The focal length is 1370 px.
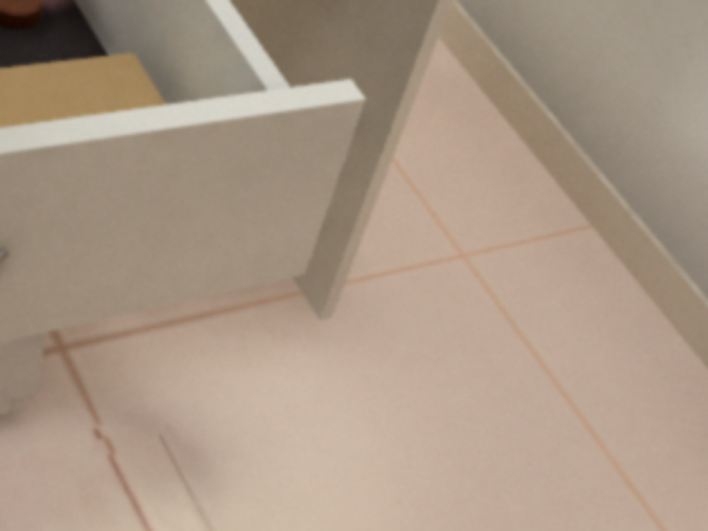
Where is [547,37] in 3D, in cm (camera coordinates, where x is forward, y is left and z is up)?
(192.0, -27.2, 32.1)

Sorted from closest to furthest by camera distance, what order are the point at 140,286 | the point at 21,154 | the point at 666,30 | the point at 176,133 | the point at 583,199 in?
1. the point at 21,154
2. the point at 176,133
3. the point at 140,286
4. the point at 666,30
5. the point at 583,199

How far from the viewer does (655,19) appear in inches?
68.38

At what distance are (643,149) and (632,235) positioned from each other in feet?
0.39

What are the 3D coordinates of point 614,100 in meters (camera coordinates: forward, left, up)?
(1.828, -0.350, 0.222)

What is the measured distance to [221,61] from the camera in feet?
2.65

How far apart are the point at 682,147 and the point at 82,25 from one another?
995 mm

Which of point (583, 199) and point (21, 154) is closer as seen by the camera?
point (21, 154)

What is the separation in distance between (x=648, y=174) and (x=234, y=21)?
1.10 metres

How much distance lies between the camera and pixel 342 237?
5.108 feet

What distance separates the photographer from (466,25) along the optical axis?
2.06 meters

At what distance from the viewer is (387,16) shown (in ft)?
4.58

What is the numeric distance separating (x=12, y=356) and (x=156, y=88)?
558 mm

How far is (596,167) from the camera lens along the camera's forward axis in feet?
6.17

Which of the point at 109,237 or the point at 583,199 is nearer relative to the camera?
the point at 109,237

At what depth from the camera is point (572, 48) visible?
1881 millimetres

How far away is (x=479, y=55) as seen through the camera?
204.4cm
